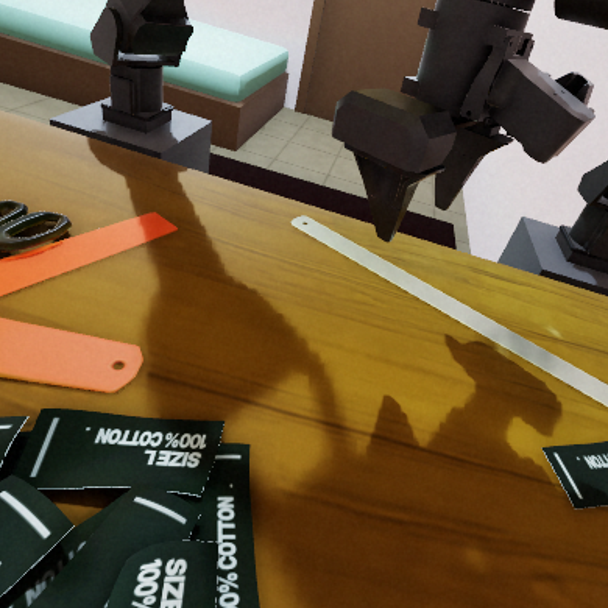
the surface at x=254, y=562 or the black tag seen at x=588, y=468 farther away: black tag seen at x=588, y=468
measured depth of the ruler seen at x=565, y=373 (inches): 14
the surface at x=172, y=563/the surface at x=94, y=346 farther from lens: surface at x=94, y=346
camera-to-surface at x=484, y=94 distance (inches): 9
the surface at x=245, y=593 camera range (inches): 9
farther from camera (the surface at x=490, y=212 vs the surface at x=233, y=529): surface at x=490, y=212
